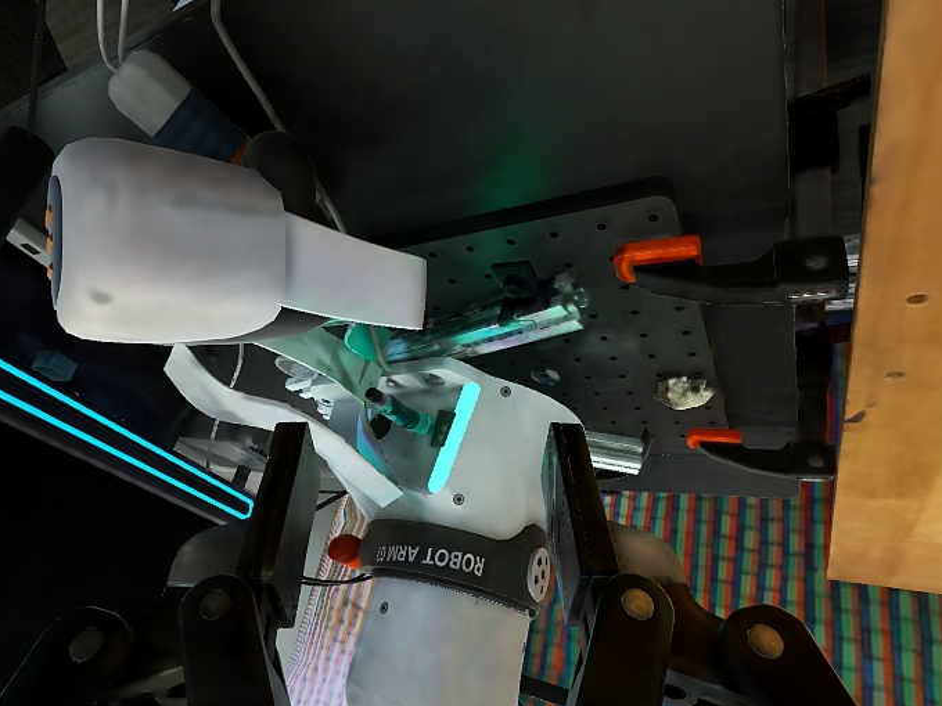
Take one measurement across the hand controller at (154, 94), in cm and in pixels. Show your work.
Real size ≈ 3.3 cm
Edge pixels: (128, 118), (179, 74)
Size in pixels = √((179 - 128)² + (118 - 74)²) = 67 px
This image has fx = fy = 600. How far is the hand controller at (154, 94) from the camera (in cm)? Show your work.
Distance from the camera = focal length · real size / size in pixels = 600 · 3.3 / 67 = 29.6 cm
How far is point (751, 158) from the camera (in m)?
0.27
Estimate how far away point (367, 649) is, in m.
0.37
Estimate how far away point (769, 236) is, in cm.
30.3
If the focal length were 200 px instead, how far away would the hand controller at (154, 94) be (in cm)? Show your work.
Distance from the camera = focal length · real size / size in pixels = 200 · 3.3 / 67 = 9.9 cm
